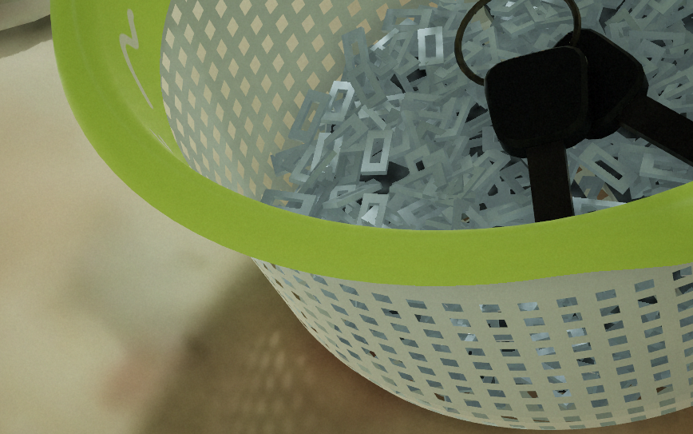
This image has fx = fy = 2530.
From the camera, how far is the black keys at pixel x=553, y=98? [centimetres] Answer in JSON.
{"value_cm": 44.2}

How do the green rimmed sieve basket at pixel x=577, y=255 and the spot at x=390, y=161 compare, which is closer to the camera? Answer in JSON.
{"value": "green rimmed sieve basket at pixel x=577, y=255"}

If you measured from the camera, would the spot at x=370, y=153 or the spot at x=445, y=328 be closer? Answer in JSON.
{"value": "spot at x=445, y=328"}

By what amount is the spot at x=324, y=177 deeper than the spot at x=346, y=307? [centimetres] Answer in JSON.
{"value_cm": 6.2}

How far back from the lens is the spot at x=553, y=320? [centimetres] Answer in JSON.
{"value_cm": 38.0}

